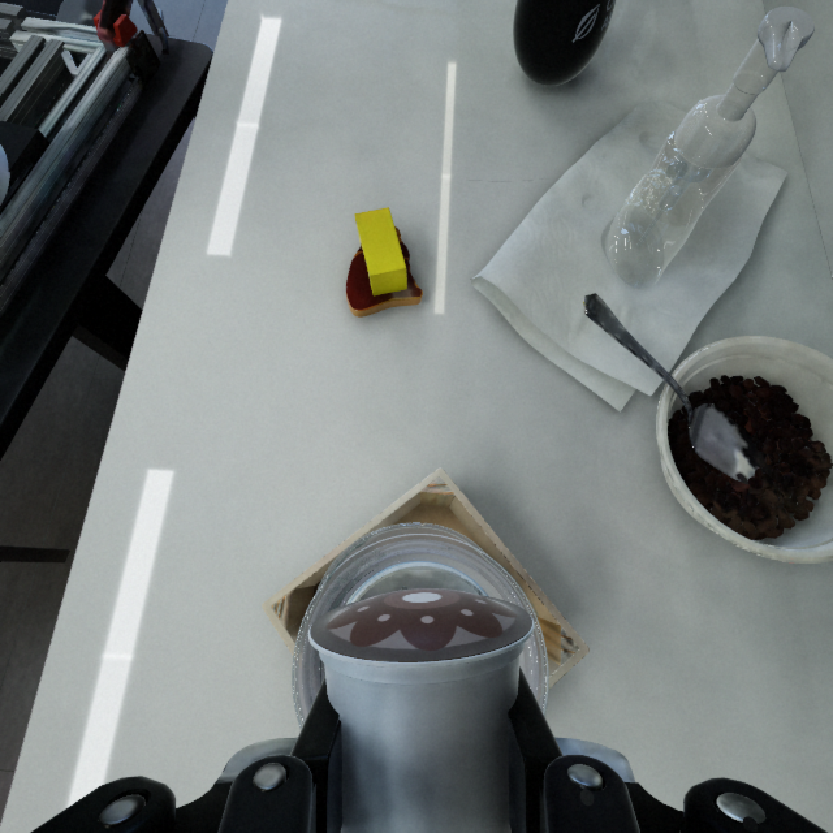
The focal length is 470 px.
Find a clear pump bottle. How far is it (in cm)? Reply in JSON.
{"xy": [637, 263], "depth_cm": 37.9}
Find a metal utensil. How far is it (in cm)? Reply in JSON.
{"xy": [712, 440], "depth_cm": 32.8}
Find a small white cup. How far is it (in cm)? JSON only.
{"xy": [447, 754], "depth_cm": 8.4}
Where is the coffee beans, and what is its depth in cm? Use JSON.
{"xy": [724, 393], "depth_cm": 34.4}
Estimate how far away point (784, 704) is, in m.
0.308
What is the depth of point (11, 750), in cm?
103.6
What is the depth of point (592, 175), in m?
0.432
